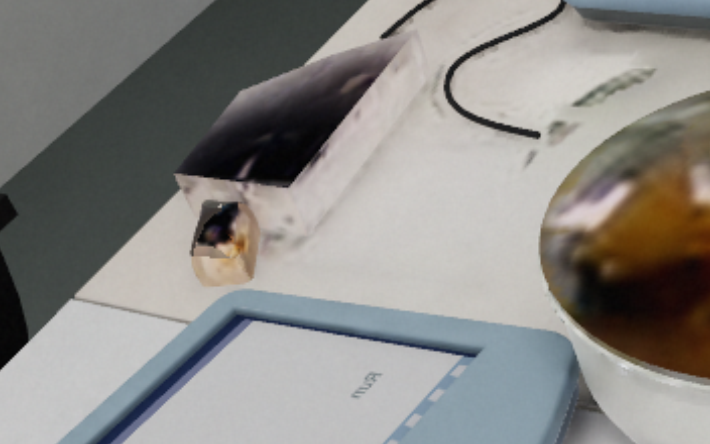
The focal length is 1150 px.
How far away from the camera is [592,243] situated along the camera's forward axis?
0.51 metres

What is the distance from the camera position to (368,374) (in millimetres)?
583

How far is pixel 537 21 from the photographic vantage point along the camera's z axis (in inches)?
35.19

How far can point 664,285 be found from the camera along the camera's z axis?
467 mm

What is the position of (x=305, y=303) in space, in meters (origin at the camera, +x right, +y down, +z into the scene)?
(-0.028, 0.046, 0.638)

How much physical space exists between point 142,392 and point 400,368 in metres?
0.15

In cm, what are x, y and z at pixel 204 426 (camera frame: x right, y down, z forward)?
(-7.8, 10.6, 58.9)

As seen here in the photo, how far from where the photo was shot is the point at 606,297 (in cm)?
48.0

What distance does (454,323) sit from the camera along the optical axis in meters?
0.58

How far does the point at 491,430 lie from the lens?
1.701ft

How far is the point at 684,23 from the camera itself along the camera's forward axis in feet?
2.65

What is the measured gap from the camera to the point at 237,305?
0.66 metres

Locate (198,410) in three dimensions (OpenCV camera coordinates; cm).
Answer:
(-8.3, 10.0, 60.1)
